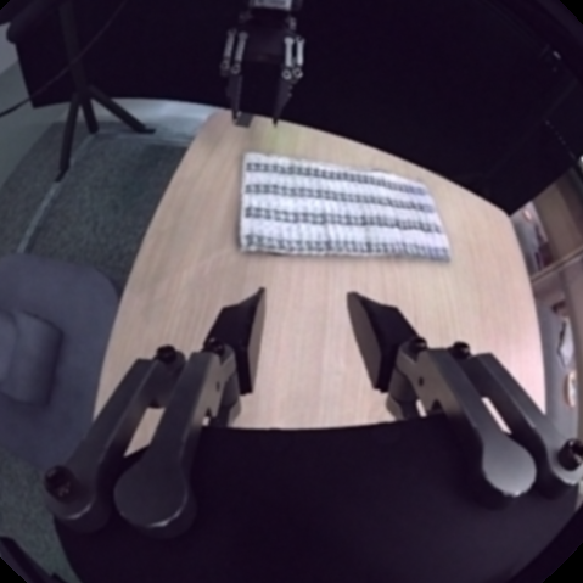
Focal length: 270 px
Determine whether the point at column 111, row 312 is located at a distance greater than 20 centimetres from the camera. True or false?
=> true
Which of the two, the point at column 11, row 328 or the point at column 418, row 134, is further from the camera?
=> the point at column 418, row 134
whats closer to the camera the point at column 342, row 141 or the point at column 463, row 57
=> the point at column 342, row 141
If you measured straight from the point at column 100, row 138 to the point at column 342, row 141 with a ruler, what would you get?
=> roughly 135.3 centimetres
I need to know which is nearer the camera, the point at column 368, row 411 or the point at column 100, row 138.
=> the point at column 368, row 411
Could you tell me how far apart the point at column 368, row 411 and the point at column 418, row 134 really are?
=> roughly 144.5 centimetres
